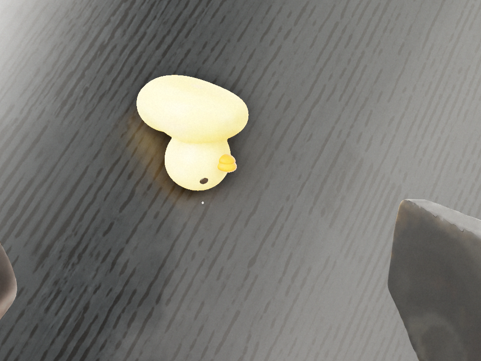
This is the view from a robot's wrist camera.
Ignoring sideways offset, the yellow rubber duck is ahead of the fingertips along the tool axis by 97mm.
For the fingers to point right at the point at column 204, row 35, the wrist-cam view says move up.
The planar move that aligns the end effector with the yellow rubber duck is 2mm right and 1mm up.
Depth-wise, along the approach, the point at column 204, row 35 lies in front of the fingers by 162mm.
